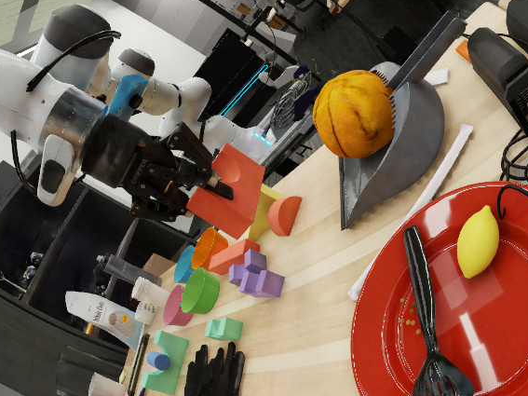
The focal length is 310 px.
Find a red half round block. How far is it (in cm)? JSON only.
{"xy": [282, 214], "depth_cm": 55.6}
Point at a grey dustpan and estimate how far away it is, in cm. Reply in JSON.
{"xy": [385, 170], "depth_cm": 35.4}
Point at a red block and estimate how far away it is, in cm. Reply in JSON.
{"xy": [215, 210], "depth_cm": 35.4}
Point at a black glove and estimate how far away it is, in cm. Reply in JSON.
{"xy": [201, 378], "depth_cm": 50.3}
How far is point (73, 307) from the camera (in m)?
0.852
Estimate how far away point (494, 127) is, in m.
0.289
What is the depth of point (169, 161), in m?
0.327
